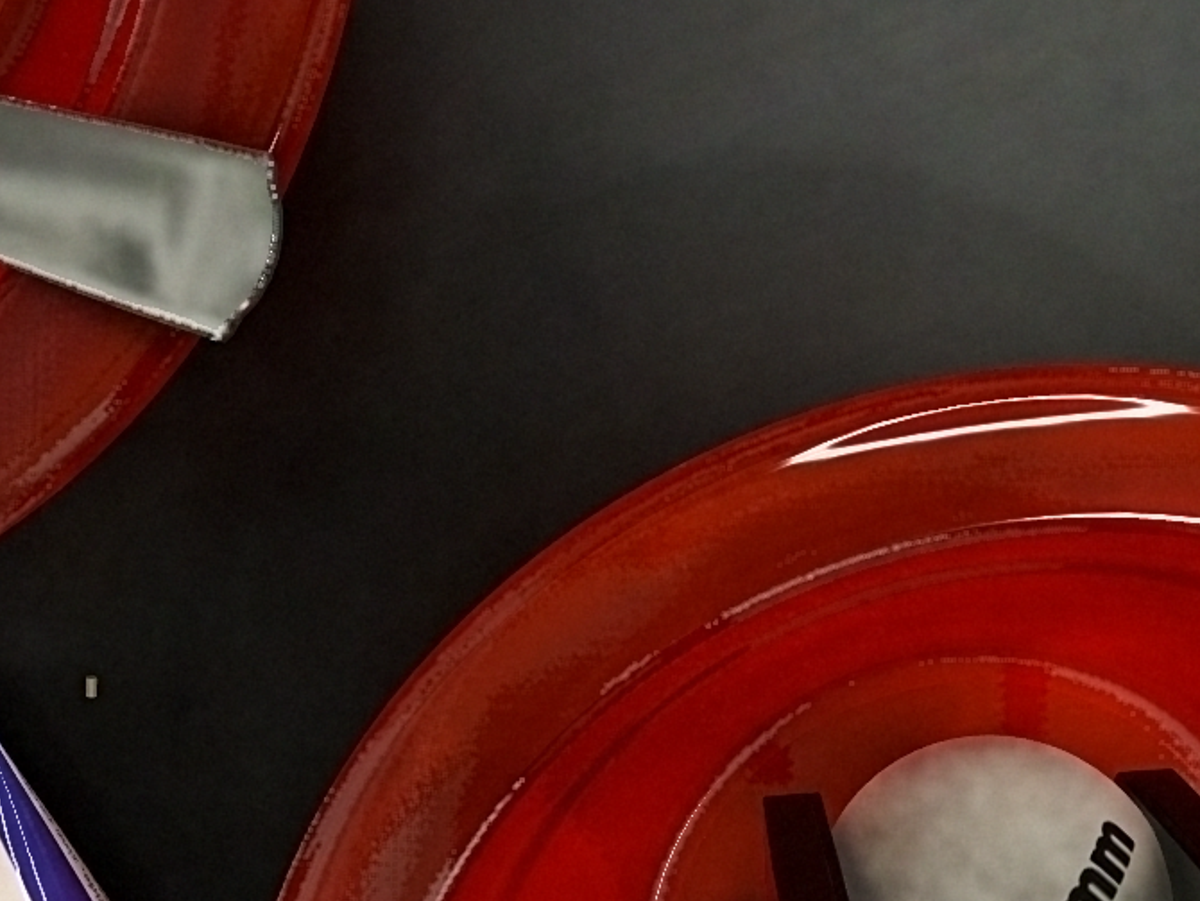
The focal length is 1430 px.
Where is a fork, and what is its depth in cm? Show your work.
Location: (45, 214)
Edge pixels: (28, 273), (65, 109)
Span in the image = sqrt((65 - 28)^2 + (273 - 109)^2) = 168 px
Actual span ≈ 1.4 cm
Depth = focal length * actual span / span in the image = 1430 * 1.4 / 168 = 11.9 cm
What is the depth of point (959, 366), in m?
0.184
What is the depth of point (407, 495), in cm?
18.5
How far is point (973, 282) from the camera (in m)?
0.182
